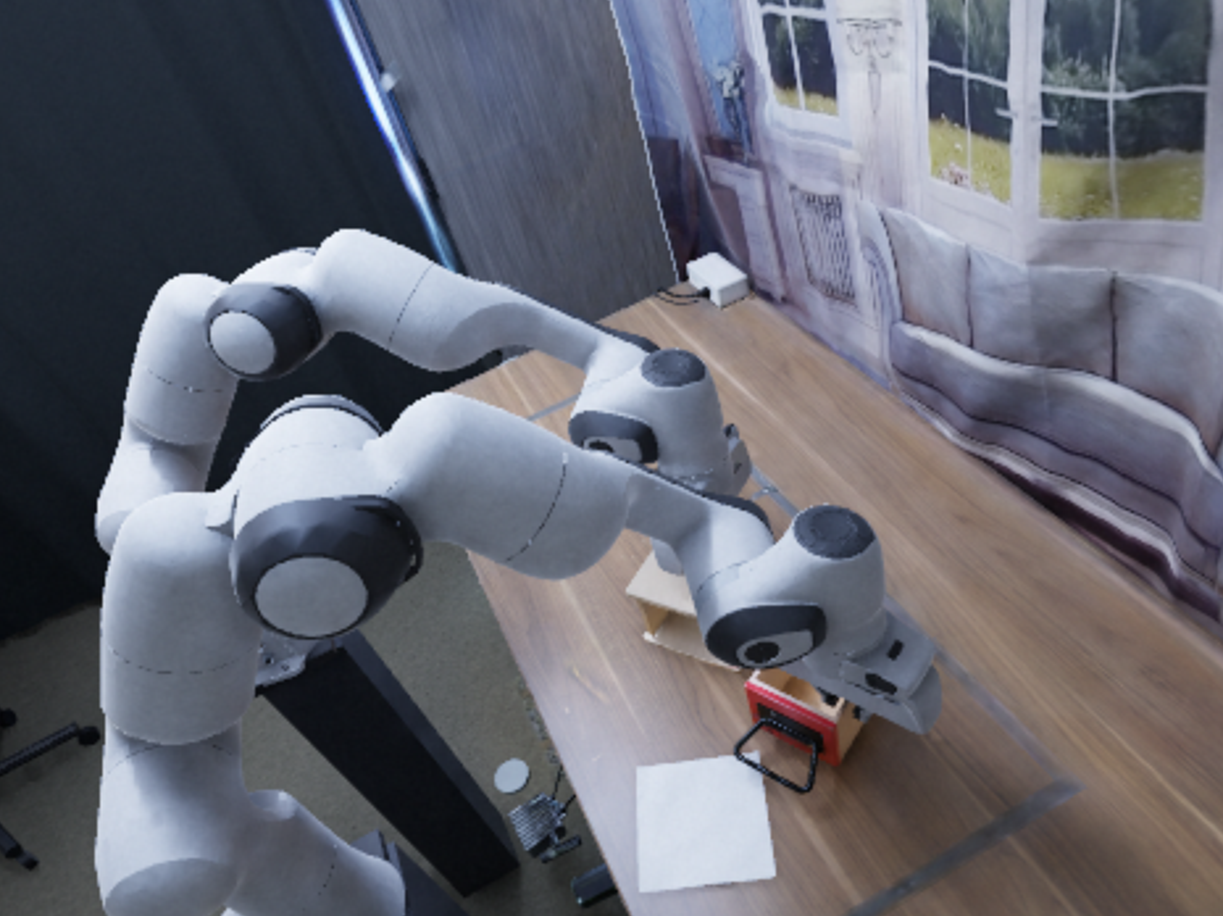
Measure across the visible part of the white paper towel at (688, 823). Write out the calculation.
True span: about 15.0 cm
Endpoints: (639, 829), (767, 814)
Span in the image = sqrt((767 - 639)^2 + (829 - 814)^2) = 129 px
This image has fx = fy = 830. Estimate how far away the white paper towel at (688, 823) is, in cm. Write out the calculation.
Depth = focal length * true span / span in the image = 830 * 15.0 / 129 = 96.5 cm
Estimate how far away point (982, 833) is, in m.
0.887
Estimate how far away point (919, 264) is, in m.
1.143
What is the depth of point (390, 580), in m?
0.557
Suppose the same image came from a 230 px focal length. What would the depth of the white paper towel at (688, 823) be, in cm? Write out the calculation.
Depth = focal length * true span / span in the image = 230 * 15.0 / 129 = 26.7 cm
